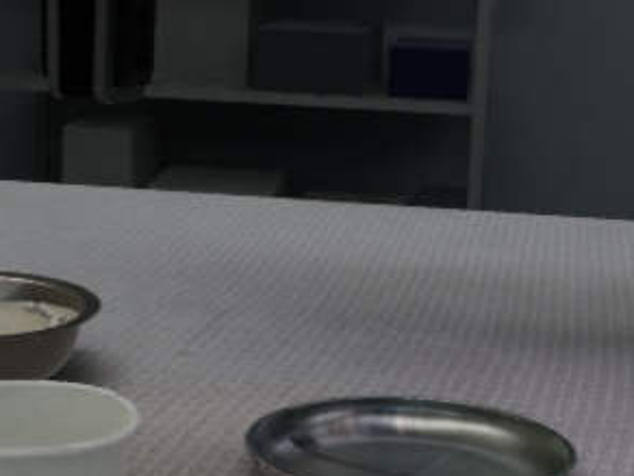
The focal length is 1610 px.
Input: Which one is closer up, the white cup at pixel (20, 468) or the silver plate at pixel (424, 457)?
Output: Should be the white cup.
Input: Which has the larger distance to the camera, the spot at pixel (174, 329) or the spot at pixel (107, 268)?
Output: The spot at pixel (107, 268) is the more distant one.
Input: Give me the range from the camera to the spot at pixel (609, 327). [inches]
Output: The camera is 38.9 inches from the spot at pixel (609, 327).
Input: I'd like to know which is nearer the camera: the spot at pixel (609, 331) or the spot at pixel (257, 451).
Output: The spot at pixel (257, 451) is nearer.
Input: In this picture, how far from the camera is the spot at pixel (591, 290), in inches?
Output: Depth: 42.6 inches.
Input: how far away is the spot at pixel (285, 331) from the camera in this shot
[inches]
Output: Estimated at 37.3 inches.
